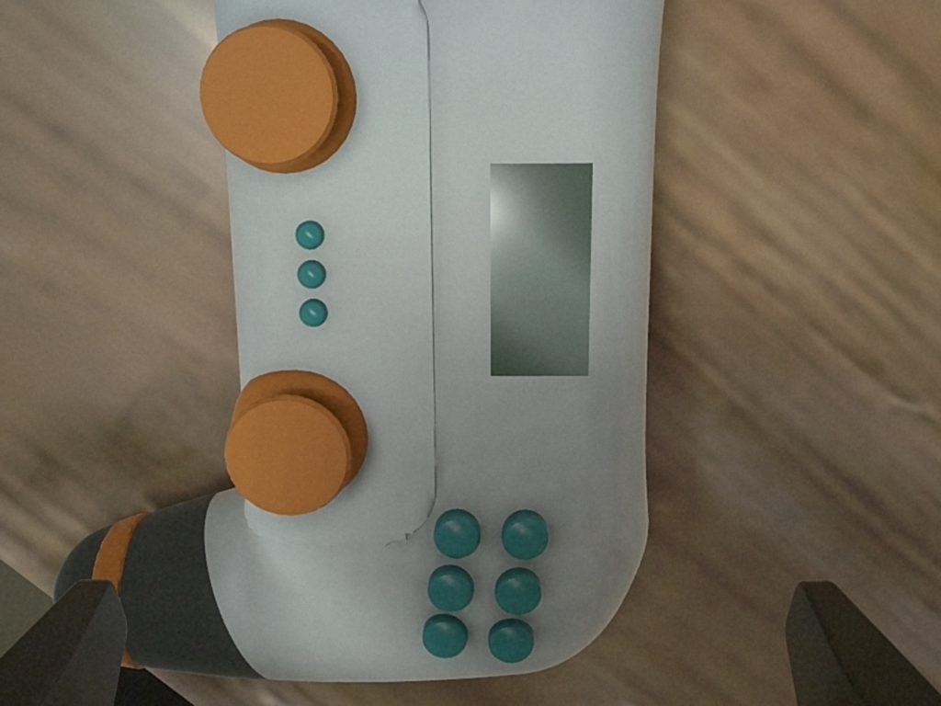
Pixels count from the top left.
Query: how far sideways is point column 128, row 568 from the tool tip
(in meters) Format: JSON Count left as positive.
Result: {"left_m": 0.058}
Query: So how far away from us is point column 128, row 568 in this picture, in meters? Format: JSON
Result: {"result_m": 0.173}
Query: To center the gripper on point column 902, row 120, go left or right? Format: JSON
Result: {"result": "right"}
